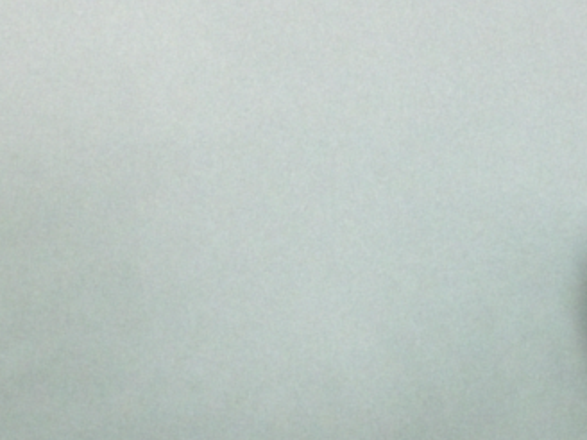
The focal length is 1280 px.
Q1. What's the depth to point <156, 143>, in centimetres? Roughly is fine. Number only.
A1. 32

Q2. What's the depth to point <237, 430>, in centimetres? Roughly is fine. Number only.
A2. 27

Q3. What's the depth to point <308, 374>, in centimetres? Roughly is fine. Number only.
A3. 28

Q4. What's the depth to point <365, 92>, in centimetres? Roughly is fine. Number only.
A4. 34

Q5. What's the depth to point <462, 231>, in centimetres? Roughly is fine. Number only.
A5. 31

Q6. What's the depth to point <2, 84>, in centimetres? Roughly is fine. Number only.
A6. 33

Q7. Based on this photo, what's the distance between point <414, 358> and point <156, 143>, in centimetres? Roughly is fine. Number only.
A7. 9

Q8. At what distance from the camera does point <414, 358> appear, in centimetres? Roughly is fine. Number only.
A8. 29

